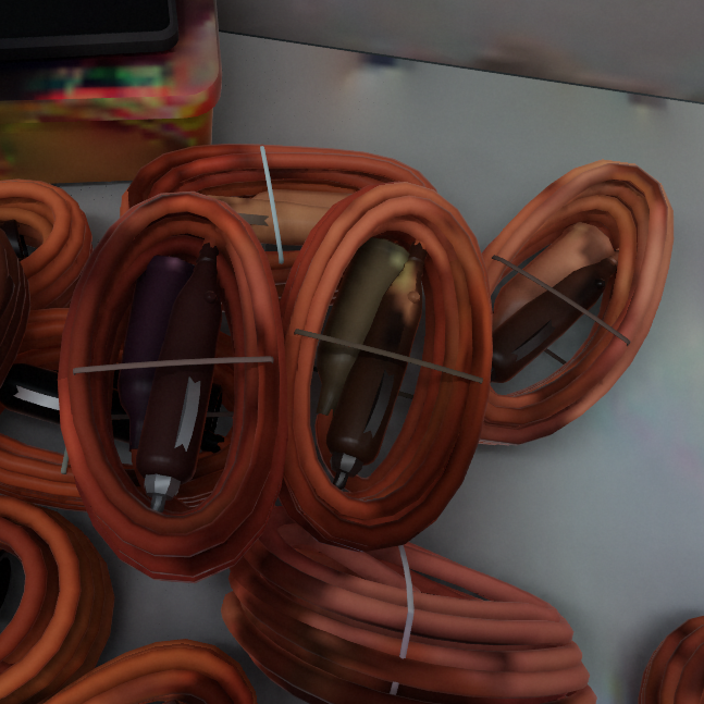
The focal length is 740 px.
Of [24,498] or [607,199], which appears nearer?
[24,498]

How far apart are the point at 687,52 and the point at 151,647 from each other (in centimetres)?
40.6

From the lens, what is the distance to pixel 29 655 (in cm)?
23.9

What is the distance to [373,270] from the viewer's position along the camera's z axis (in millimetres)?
292

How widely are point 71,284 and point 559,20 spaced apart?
29.4 cm

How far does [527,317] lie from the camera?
0.326 metres

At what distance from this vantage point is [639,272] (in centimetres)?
34.5

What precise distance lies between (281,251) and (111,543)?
142 mm

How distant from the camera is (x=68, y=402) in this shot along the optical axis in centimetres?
23.4

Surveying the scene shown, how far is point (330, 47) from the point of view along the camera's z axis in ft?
1.430

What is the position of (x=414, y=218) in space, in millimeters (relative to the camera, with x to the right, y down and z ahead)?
(24, -54, 302)

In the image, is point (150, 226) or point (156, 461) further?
point (150, 226)

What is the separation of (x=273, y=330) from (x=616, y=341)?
0.153 meters

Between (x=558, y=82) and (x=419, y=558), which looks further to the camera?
(x=558, y=82)

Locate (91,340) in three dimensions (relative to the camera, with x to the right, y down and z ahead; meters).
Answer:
(-0.089, -0.004, 0.245)

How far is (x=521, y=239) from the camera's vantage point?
333mm

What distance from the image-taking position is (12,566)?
274mm

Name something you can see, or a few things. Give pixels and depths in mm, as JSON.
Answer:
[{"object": "orange coil", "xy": [163, 387], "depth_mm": 244}]
